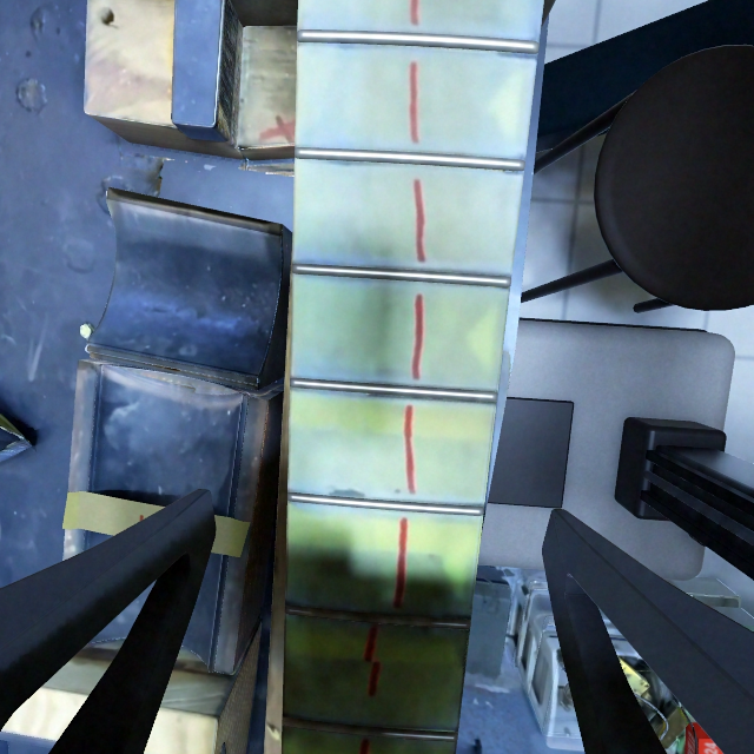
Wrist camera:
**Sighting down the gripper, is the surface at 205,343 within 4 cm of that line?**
No.

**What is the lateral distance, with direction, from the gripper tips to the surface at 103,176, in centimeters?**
12.2 cm to the left.

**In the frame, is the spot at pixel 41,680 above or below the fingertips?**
Below.

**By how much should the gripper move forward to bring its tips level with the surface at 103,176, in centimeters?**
Approx. 12.3 cm.

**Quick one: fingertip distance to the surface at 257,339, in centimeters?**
Approx. 8.4 cm.

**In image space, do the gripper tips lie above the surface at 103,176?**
No.

